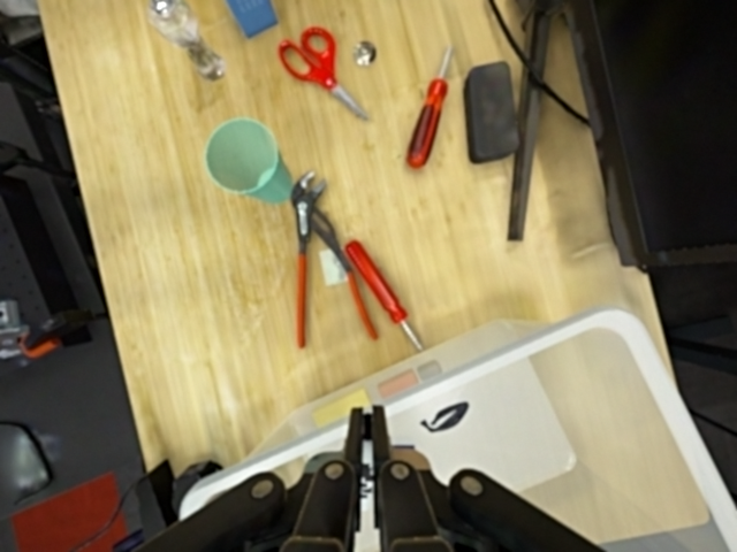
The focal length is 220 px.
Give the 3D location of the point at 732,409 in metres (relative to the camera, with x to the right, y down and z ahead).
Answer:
(1.621, 0.597, 0.994)

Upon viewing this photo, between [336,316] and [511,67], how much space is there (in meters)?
0.416

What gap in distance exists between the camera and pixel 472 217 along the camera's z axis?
305 mm

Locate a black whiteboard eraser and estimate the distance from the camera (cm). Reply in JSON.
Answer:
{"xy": [486, 139], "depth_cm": 28.1}

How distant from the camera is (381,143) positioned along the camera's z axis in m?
0.311

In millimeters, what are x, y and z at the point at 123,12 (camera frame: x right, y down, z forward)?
(-360, -389, 329)

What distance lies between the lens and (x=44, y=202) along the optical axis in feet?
1.202

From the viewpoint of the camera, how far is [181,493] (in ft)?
0.974

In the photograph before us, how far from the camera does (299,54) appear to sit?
308 millimetres

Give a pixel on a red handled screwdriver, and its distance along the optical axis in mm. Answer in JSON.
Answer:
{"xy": [418, 146], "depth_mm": 276}

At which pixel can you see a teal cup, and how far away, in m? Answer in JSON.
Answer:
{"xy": [242, 153], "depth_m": 0.273}

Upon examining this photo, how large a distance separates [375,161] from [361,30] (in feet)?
0.609

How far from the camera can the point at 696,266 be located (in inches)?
39.49

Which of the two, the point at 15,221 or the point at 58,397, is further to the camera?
the point at 58,397

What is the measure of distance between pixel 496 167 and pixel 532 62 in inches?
5.04

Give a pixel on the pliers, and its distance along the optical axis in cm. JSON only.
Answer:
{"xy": [305, 211], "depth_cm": 30.2}

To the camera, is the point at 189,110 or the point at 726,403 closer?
the point at 189,110

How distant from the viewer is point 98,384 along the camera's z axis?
0.361 metres

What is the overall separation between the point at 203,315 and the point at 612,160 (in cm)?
51.7

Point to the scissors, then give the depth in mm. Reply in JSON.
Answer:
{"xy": [325, 59], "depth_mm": 306}

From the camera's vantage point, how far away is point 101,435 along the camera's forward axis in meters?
0.361

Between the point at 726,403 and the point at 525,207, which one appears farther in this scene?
the point at 726,403
